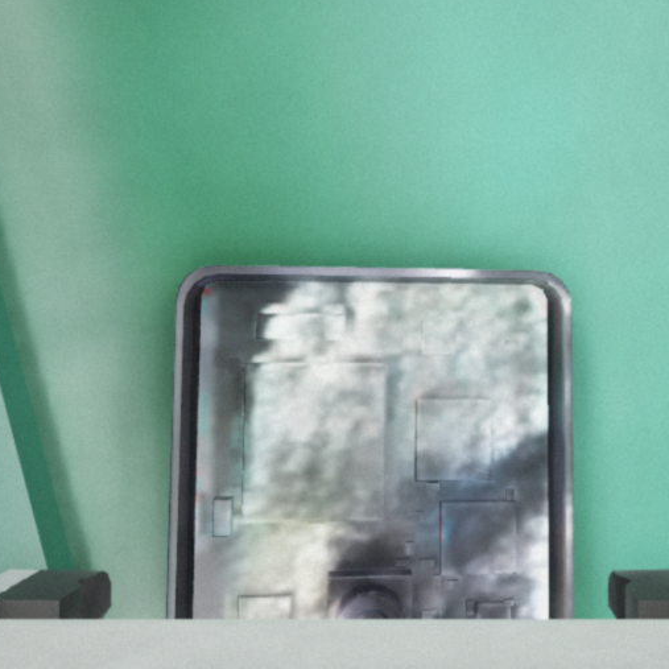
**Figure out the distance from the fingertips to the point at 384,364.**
The point at 384,364 is 0.047 m away.

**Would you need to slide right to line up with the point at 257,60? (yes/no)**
No.

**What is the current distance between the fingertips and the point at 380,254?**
That's about 0.075 m.

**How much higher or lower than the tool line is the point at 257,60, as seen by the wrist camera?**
A correction of 0.104 m up.

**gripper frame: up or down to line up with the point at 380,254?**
Move up.

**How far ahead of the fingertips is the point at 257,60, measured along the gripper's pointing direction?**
Something like 0.038 m.

